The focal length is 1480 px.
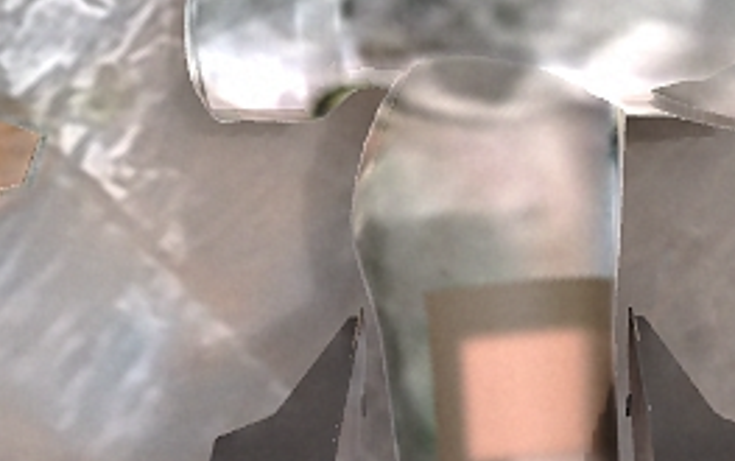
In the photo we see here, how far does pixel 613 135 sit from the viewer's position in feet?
0.56

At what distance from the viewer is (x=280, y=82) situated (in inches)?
6.86

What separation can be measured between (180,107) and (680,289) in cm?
7.8

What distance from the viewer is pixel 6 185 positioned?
0.22 meters

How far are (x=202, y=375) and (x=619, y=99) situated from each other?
0.271ft

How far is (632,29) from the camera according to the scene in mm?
164

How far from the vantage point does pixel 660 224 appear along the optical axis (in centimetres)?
21.5

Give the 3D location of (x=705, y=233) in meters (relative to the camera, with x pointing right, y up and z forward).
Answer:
(0.049, 0.000, 0.214)

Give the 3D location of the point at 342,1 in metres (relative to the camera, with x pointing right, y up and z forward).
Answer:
(-0.003, 0.027, 0.173)

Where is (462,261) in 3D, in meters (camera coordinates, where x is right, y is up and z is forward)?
(0.010, -0.003, 0.163)

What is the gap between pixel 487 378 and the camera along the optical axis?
16.2 centimetres

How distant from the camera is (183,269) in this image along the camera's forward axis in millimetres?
220

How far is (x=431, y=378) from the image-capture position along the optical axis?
0.16 meters

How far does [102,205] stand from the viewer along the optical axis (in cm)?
22.1
